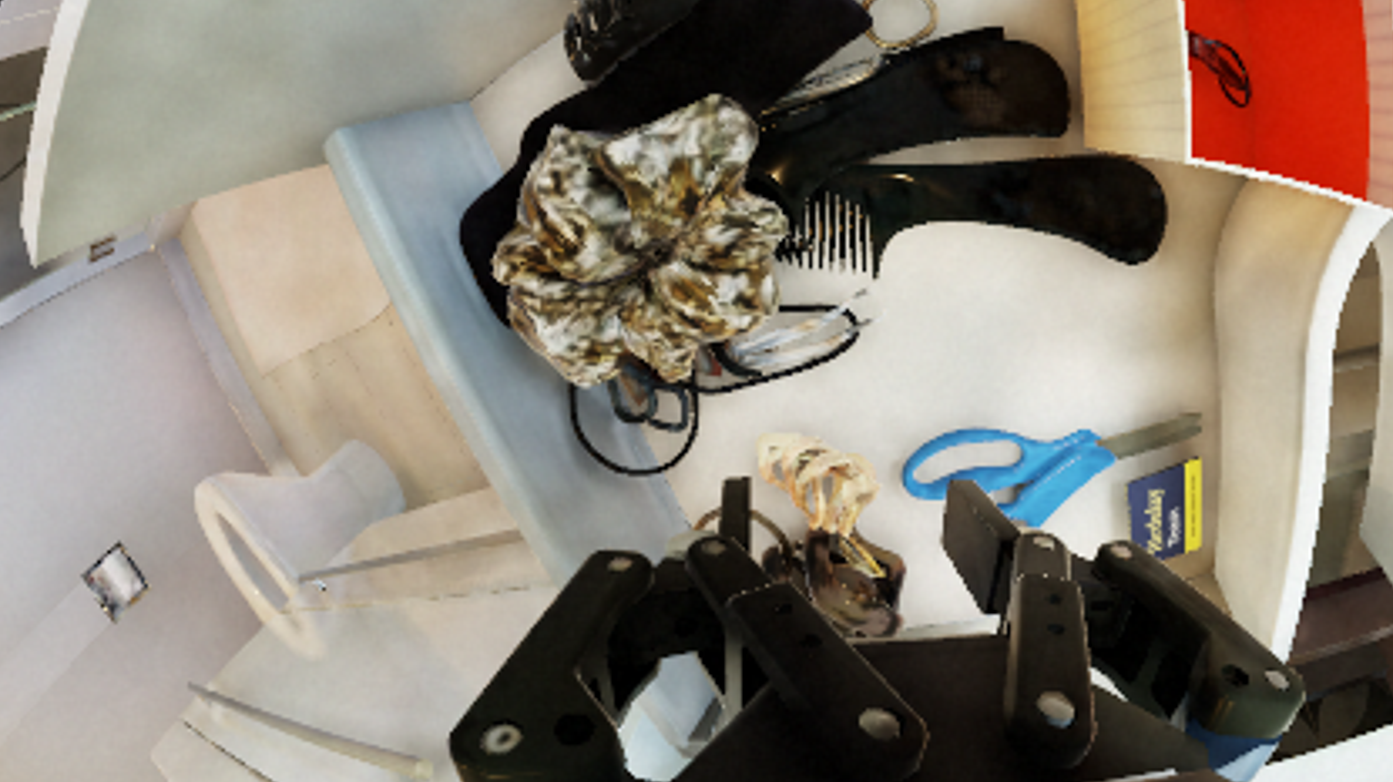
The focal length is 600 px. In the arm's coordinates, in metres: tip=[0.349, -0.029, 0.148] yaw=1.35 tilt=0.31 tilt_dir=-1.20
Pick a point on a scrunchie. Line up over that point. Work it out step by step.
Scrunchie: at (639, 206)
Where the gripper would land: (872, 378)
Offset right in the picture ≈ -0.070 m
Offset up in the picture ≈ 0.075 m
Picture right, in the arm's axes = (cos(yaw), sin(yaw)) = (cos(1.35), sin(1.35)) = (0.219, 0.976)
Picture up, in the arm's axes = (-sin(yaw), cos(yaw)) = (-0.976, 0.219)
Move = offset right × picture right + offset up × picture up = -0.070 × (0.219, 0.976) + 0.075 × (-0.976, 0.219) = (-0.089, -0.052) m
Target = tip + move = (0.349, -0.029) + (-0.089, -0.052) = (0.260, -0.081) m
Length of the move = √((-0.089)² + (-0.052)²) = 0.103 m
Lined up to begin with (within 0.02 m)? 0.103 ≥ 0.02, so no
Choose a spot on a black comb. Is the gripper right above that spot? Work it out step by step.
Black comb: at (941, 85)
Where the gripper would land: (872, 378)
Offset right in the picture ≈ 0.018 m
Offset up in the picture ≈ 0.117 m
Picture right, in the arm's axes = (cos(yaw), sin(yaw)) = (cos(1.35), sin(1.35)) = (0.219, 0.976)
Picture up, in the arm's axes = (-sin(yaw), cos(yaw)) = (-0.976, 0.219)
Move = offset right × picture right + offset up × picture up = 0.018 × (0.219, 0.976) + 0.117 × (-0.976, 0.219) = (-0.110, 0.043) m
Target = tip + move = (0.349, -0.029) + (-0.110, 0.043) = (0.239, 0.014) m
Length of the move = √((-0.110)² + 0.043²) = 0.118 m
Lined up (within 0.02 m)? 0.118 ≥ 0.02, so no
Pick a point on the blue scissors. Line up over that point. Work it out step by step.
Blue scissors: at (1089, 454)
Where the gripper would land: (872, 378)
Offset right in the picture ≈ 0.094 m
Offset up in the picture ≈ -0.014 m
Picture right, in the arm's axes = (cos(yaw), sin(yaw)) = (cos(1.35), sin(1.35)) = (0.219, 0.976)
Picture up, in the arm's axes = (-sin(yaw), cos(yaw)) = (-0.976, 0.219)
Move = offset right × picture right + offset up × picture up = 0.094 × (0.219, 0.976) + (-0.014) × (-0.976, 0.219) = (0.034, 0.089) m
Target = tip + move = (0.349, -0.029) + (0.034, 0.089) = (0.383, 0.060) m
Length of the move = √(0.034² + 0.089²) = 0.095 m
Lined up to begin with (within 0.02 m)? 0.095 ≥ 0.02, so no
